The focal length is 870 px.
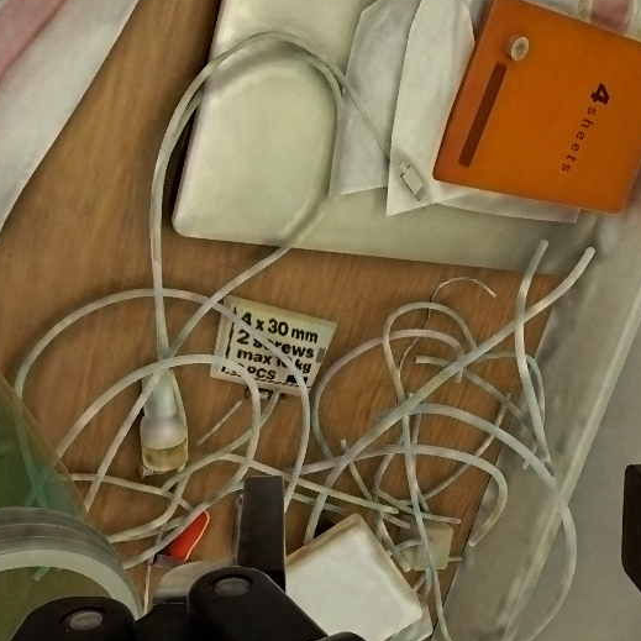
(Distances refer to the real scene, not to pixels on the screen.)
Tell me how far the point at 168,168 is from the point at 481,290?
0.793ft

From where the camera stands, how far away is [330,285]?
0.475 meters

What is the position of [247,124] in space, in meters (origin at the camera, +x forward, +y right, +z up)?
(0.388, -0.033, 0.088)

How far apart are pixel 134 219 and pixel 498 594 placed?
15.96 inches

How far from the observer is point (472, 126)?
45.1 centimetres

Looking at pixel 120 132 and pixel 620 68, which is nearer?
pixel 120 132

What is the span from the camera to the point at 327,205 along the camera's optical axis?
17.08 inches

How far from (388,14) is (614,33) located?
0.151m

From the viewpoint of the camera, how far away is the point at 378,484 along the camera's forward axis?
21.54 inches

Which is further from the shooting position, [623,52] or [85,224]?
[623,52]

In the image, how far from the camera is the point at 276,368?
18.36 inches

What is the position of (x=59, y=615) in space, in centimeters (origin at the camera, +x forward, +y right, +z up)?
(10.9, -3.3, -3.7)

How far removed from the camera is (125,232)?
38.9cm

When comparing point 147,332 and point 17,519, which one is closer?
point 17,519

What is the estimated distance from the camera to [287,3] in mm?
376

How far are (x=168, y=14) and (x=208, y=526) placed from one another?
277 millimetres

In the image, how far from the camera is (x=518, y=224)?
0.528m

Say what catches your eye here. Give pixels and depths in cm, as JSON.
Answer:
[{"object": "plug", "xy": [169, 445], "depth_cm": 42.1}, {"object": "orange box", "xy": [509, 121], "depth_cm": 46.4}]
